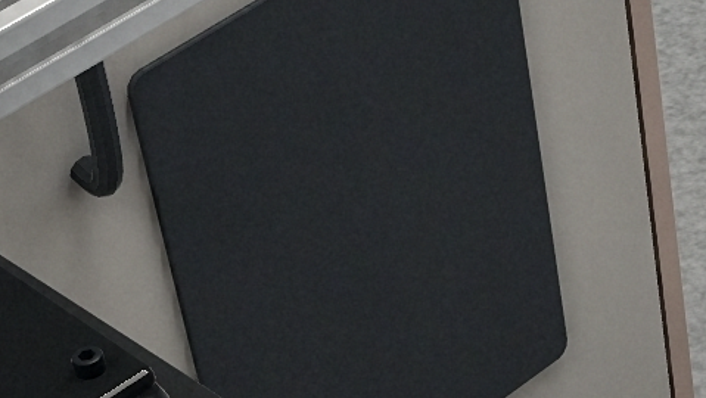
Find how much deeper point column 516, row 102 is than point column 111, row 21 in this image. 30.6 cm
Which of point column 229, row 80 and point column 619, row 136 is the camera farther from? point column 619, row 136
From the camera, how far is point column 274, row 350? 84.6 cm
